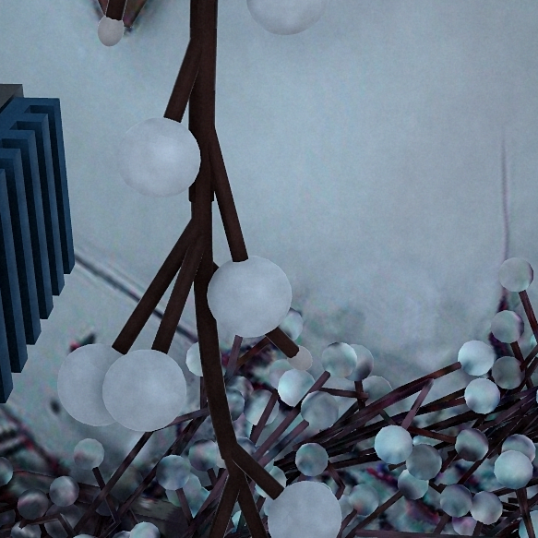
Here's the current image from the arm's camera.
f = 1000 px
With 4 cm more along my pointing direction, would I still be short of the dark branch near (x=249, y=291)?
A: Yes
B: No
-> B
With 8 cm more along my pointing direction, would I still be short of pixel (x=420, y=488)?
A: No
B: Yes
-> B
With 12 cm more along my pointing direction, would I still be short of pixel (x=519, y=522)?
A: No
B: Yes
-> B
need to line the fingers up with the dark branch near (x=249, y=291), which way, left or right?
A: right
B: left
-> B
